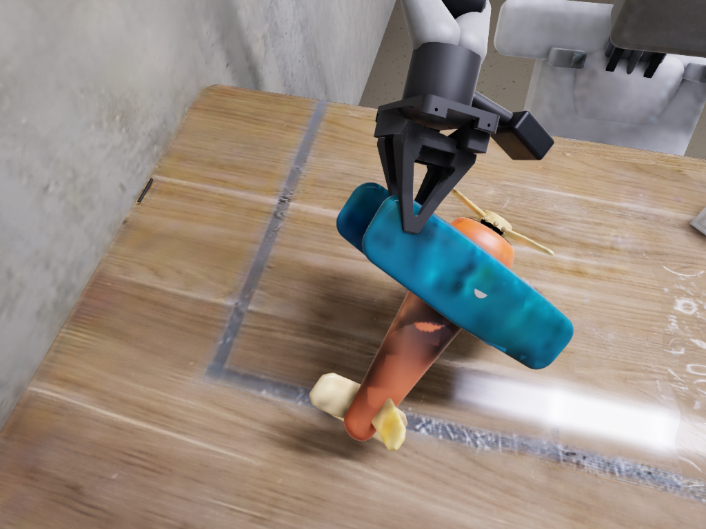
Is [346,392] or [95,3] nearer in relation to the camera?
[346,392]

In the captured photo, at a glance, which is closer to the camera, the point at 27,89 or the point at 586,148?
the point at 27,89

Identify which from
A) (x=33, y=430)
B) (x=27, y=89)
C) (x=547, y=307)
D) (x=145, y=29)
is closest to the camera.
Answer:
(x=547, y=307)

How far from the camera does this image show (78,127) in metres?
0.62

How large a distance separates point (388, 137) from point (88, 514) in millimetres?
522

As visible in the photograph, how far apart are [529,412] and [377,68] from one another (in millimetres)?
1878

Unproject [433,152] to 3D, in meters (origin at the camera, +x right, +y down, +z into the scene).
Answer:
(0.064, -0.089, 0.385)

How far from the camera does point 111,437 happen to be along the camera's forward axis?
1.902 feet

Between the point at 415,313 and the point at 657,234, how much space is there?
1.385 ft

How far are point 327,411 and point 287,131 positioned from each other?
0.49 meters

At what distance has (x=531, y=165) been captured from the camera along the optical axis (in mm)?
736

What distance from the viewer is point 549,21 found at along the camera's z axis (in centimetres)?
90.9

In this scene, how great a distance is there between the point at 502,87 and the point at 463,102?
1838 millimetres

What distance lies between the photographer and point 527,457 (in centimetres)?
54.1

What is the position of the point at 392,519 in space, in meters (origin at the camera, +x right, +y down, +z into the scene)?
(0.043, 0.273, 0.520)

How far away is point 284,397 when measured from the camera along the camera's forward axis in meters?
0.59

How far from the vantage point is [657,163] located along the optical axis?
723mm

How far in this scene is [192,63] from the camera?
83.6 cm

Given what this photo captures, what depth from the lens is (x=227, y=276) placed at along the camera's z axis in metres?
0.68

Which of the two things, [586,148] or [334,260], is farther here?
[586,148]

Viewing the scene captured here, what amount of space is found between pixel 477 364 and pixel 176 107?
0.63 meters

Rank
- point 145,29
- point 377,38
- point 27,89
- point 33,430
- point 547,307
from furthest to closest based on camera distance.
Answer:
point 377,38, point 145,29, point 33,430, point 27,89, point 547,307

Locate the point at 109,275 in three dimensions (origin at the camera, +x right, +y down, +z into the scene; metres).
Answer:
(-0.346, 0.015, 0.689)
